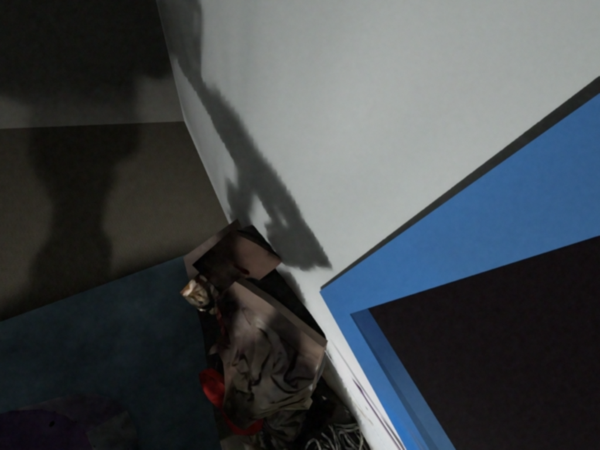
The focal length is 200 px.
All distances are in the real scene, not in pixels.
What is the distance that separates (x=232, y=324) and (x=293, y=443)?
1.188 feet

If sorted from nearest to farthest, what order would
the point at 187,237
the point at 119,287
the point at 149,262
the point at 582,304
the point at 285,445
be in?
the point at 582,304
the point at 285,445
the point at 119,287
the point at 149,262
the point at 187,237

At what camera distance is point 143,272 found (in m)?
1.09

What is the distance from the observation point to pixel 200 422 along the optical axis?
857 millimetres

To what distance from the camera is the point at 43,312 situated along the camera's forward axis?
2.976 feet

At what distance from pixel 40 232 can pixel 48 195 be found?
257 mm

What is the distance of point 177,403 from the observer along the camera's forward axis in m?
0.87

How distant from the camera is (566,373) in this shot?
175mm

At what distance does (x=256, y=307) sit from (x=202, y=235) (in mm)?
938

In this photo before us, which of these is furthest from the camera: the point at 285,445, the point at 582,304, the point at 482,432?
the point at 285,445

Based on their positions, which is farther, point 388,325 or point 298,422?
point 298,422

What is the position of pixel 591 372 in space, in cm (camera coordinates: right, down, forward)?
(24.1, 12.2, 16.3)

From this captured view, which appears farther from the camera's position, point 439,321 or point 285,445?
point 285,445

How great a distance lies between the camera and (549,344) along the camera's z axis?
0.18m

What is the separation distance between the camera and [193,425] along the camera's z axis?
33.35 inches

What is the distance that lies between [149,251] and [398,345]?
1338mm

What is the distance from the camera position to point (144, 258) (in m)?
1.13

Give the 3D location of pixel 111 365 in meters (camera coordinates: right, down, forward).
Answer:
(-0.840, 0.627, 0.875)

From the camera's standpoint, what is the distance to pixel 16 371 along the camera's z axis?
797mm

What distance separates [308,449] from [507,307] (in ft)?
2.03

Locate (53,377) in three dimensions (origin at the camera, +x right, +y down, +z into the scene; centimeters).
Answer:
(-102.0, 63.2, 81.4)

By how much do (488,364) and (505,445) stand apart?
111 mm
